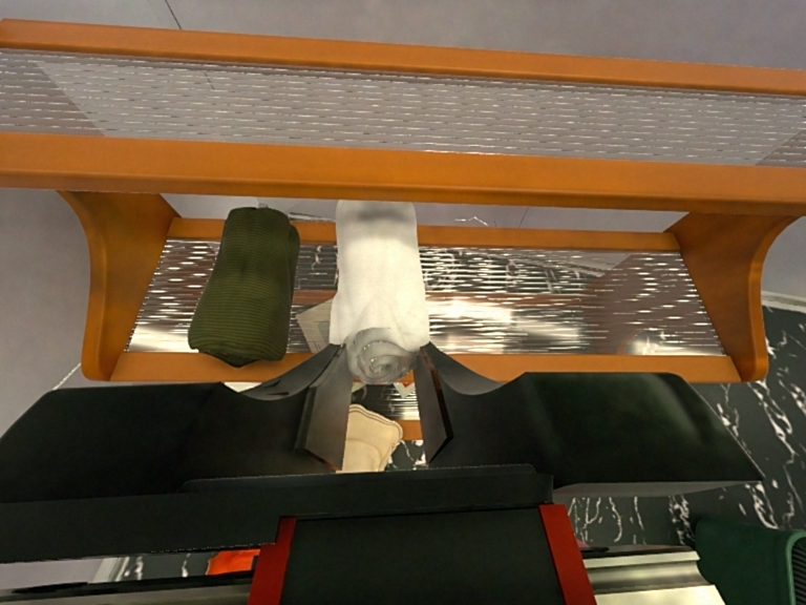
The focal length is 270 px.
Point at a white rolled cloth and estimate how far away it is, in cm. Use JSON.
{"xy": [383, 272], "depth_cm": 12.0}
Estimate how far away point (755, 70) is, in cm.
15.2
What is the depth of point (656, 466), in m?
0.028
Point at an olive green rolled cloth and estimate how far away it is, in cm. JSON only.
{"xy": [235, 321], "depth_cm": 15.2}
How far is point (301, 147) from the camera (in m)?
0.108
